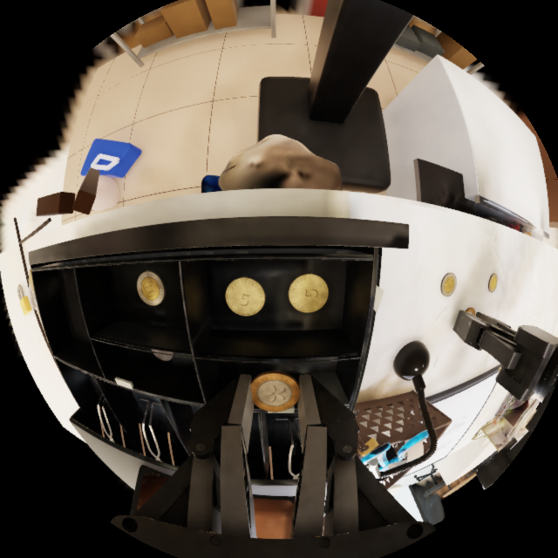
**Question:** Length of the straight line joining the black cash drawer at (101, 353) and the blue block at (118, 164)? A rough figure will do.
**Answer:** 119 centimeters

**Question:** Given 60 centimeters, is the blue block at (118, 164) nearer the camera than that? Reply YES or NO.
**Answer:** NO

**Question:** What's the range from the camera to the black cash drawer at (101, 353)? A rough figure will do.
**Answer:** 11 centimeters

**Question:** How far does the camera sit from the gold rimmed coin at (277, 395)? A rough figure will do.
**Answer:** 10 centimeters

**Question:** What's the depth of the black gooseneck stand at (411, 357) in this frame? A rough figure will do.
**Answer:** 17 centimeters

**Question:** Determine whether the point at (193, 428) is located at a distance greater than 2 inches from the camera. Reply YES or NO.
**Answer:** YES

